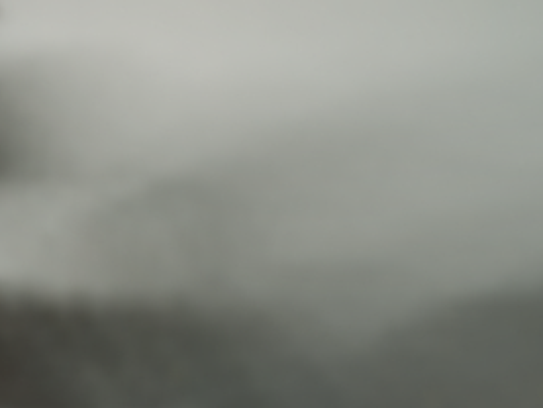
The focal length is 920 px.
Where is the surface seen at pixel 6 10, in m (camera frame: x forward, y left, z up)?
(0.215, 0.063, 0.046)

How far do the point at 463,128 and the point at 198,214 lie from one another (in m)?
0.060

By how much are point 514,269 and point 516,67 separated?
42 mm

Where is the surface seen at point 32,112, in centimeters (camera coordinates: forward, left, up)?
(21.4, 5.6, 2.2)

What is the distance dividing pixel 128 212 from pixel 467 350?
0.081 metres

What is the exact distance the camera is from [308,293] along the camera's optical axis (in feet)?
0.669

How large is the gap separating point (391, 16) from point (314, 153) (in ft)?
0.110

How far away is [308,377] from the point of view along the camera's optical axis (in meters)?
0.204

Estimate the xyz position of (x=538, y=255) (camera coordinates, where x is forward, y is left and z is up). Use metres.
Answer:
(0.197, -0.055, -0.011)

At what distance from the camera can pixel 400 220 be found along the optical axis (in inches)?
7.93

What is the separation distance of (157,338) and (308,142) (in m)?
0.056

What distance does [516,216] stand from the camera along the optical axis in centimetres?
19.8

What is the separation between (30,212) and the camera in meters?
0.214

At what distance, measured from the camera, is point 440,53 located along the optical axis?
0.659 feet

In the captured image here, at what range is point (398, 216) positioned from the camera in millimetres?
201

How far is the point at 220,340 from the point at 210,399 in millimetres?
14

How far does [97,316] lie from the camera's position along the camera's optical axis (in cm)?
21.1

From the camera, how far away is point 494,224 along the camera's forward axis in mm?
199
